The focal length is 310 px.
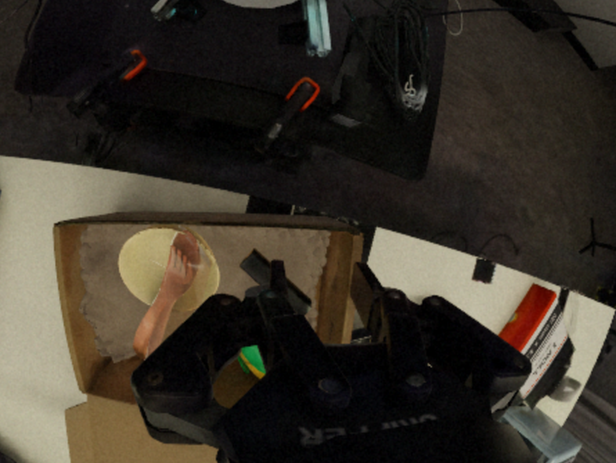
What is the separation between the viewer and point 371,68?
0.385m

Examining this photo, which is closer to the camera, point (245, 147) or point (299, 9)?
point (299, 9)

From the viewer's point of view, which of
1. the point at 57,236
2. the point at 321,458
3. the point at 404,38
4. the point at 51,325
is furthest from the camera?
the point at 404,38

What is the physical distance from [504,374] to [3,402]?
60.5 cm

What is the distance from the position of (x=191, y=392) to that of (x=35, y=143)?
4.304 ft

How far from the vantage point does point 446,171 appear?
1278mm

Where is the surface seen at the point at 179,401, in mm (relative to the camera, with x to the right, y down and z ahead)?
(-33, 45, 67)

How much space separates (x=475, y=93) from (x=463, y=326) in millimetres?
1583

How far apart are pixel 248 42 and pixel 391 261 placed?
1.060ft

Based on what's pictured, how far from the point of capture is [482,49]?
4.167 feet

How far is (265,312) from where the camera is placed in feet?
0.363

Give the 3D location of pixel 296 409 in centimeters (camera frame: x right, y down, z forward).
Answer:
(-0.2, 4.5, 7.0)

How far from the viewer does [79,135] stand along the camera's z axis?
0.871 m

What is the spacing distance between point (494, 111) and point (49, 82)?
5.691 ft

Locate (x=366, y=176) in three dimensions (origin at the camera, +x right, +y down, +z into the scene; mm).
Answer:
(229, -214, 1179)

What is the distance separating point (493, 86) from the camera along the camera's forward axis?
1.310 m

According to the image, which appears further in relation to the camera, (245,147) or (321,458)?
(245,147)

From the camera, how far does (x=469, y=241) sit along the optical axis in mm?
1368

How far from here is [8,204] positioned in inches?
9.46

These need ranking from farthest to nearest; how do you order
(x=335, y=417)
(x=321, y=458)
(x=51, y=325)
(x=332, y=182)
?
(x=332, y=182)
(x=51, y=325)
(x=335, y=417)
(x=321, y=458)

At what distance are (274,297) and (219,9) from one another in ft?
1.233

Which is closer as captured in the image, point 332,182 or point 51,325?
point 51,325

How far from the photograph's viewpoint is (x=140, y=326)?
23.6 centimetres
